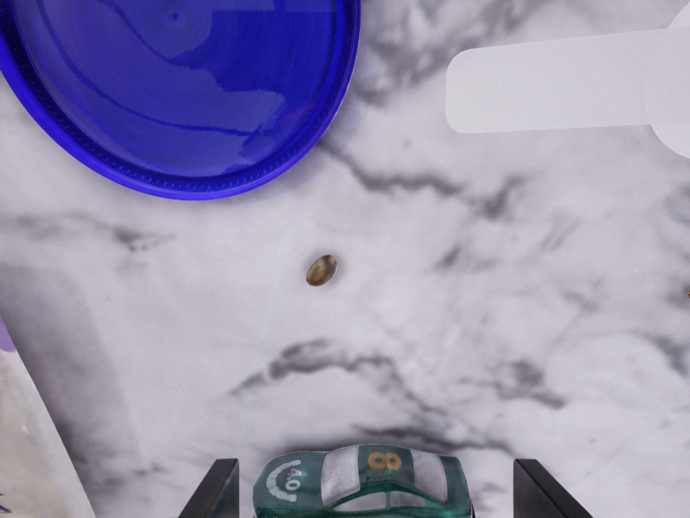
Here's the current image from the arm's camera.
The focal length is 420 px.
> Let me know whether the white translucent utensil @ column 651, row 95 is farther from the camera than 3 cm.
Yes
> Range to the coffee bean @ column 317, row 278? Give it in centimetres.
It's 12.1 cm away.
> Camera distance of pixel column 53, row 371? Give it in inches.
5.6 in, roughly.
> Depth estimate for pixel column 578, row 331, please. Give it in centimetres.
I'd say 13.3 cm.
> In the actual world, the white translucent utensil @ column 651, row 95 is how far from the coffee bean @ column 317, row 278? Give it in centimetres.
~8.6 cm
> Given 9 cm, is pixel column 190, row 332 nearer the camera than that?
No
